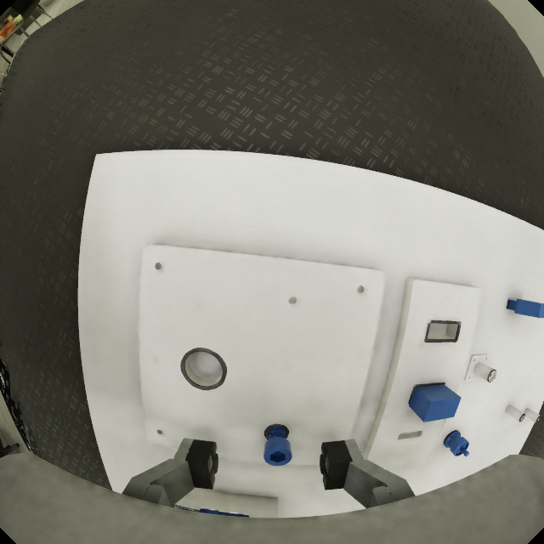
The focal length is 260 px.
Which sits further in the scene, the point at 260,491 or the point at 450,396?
the point at 260,491

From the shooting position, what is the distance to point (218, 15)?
0.114m

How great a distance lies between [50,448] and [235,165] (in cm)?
28.0

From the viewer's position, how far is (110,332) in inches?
4.61

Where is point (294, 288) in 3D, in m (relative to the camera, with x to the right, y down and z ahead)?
(0.009, 0.007, 0.108)

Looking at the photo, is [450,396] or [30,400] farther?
[30,400]

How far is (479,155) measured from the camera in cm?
12.0

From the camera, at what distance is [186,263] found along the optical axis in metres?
0.107

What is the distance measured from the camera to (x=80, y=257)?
0.377ft

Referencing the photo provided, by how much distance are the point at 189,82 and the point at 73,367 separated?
0.635 ft

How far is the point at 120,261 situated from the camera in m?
0.115

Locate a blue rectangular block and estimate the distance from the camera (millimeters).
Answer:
[426,408], 96 millimeters

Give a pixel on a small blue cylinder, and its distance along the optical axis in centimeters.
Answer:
[276, 446], 9.3 centimeters

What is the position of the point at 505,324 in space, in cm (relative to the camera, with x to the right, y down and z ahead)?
(15.5, 3.5, 11.8)

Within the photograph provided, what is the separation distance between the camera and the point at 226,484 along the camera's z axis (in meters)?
0.123

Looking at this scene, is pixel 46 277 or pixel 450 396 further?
pixel 46 277

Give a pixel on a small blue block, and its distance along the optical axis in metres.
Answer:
(536, 308), 0.093 metres

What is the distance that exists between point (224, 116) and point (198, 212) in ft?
0.187

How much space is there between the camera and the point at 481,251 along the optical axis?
11.6 centimetres

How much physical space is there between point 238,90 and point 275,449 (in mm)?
180
